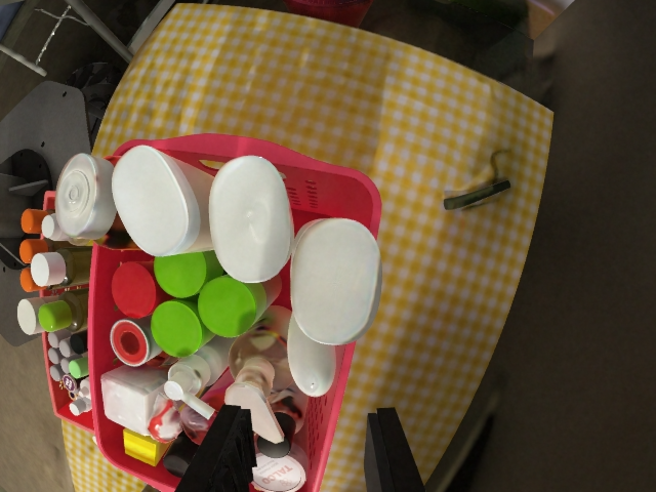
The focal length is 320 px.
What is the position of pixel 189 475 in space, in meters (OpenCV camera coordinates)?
(-0.036, 0.059, 0.063)

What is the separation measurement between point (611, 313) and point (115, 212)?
0.564 metres

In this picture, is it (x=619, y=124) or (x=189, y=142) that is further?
(x=619, y=124)

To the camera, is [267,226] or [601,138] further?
[601,138]

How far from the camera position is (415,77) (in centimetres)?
32.2

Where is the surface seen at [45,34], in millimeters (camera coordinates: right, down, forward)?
(-1145, -858, 739)

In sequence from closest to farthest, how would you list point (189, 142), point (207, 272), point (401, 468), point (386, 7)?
point (401, 468)
point (189, 142)
point (207, 272)
point (386, 7)

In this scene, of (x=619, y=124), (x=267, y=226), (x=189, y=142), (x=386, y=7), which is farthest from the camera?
(x=386, y=7)

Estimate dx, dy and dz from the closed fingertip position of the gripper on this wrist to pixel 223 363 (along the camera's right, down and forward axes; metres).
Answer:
(-0.079, 0.027, 0.144)

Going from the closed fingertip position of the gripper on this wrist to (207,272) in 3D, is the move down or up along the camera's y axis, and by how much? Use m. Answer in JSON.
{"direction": "up", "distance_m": 0.052}

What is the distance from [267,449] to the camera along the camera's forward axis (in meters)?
0.187

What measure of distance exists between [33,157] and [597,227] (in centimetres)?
104.5

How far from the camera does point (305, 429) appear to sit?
0.254 meters

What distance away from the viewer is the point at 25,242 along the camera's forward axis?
0.197 meters

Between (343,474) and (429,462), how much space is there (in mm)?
109

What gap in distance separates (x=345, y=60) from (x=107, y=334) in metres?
0.355

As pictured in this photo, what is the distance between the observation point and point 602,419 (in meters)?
0.270

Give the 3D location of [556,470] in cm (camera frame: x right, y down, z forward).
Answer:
(32.8, 32.3, 30.0)

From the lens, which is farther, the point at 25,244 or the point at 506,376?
the point at 506,376

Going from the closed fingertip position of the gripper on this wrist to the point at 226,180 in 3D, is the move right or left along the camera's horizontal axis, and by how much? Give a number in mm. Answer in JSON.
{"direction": "left", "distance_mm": 38}

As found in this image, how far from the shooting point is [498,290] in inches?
12.80

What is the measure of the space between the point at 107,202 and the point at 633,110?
693mm

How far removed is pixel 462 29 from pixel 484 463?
3.575 feet

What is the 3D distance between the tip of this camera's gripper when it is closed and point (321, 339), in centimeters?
4.6

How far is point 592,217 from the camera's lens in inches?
16.56

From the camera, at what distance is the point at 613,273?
13.61 inches

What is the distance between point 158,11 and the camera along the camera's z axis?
20.57 inches
